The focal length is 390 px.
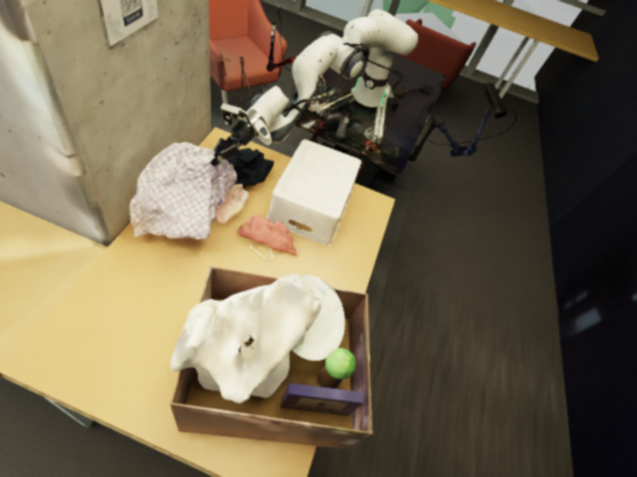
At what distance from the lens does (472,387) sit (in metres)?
2.131

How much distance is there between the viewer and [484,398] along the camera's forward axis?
210.6cm

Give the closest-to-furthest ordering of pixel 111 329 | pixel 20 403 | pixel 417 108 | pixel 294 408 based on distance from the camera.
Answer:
pixel 294 408, pixel 111 329, pixel 20 403, pixel 417 108

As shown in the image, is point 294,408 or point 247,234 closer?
point 294,408

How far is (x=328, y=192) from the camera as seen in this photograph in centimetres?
152.2

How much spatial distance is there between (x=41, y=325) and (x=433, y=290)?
2.025 metres

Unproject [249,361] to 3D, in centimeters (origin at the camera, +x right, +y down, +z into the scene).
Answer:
(-16.1, 28.6, 90.4)

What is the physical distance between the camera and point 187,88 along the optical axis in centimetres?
146.5

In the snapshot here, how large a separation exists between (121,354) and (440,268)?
198.1 centimetres

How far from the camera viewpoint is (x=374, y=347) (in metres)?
2.148

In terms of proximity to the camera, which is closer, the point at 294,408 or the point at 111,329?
the point at 294,408

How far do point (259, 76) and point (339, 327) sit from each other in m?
2.210

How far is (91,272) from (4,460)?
0.948m

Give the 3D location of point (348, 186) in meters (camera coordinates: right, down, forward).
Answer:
(0.121, -0.208, 1.553)

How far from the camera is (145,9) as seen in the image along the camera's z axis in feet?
3.510

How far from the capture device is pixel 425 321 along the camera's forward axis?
2311mm

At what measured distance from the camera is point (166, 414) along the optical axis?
1.094m
